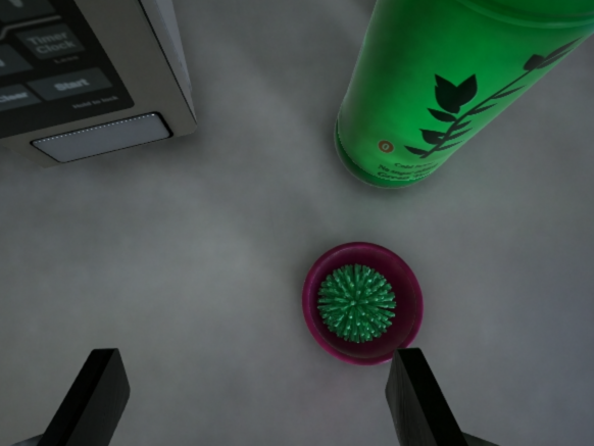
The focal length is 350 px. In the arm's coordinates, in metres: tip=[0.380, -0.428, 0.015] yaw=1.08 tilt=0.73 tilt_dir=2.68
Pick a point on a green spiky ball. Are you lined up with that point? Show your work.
Green spiky ball: at (345, 288)
Spot straight below the gripper: (266, 323)
Gap right in the picture ≈ 0.040 m
Gap up in the picture ≈ 0.019 m
Picture right, in the arm's axes = (cos(yaw), sin(yaw)) = (cos(1.08), sin(1.08)) = (0.471, 0.882)
Picture up, in the arm's axes = (-sin(yaw), cos(yaw)) = (-0.882, 0.471)
Move = gap right × picture right + gap up × picture up = 0.040 × (0.471, 0.882) + 0.019 × (-0.882, 0.471) = (0.002, 0.044) m
New position = tip + move = (0.380, -0.428) + (0.002, 0.044) = (0.382, -0.384) m
Length of the move = √(0.002² + 0.044²) = 0.044 m
Lined up (within 0.02 m)? 0.044 ≥ 0.02, so no
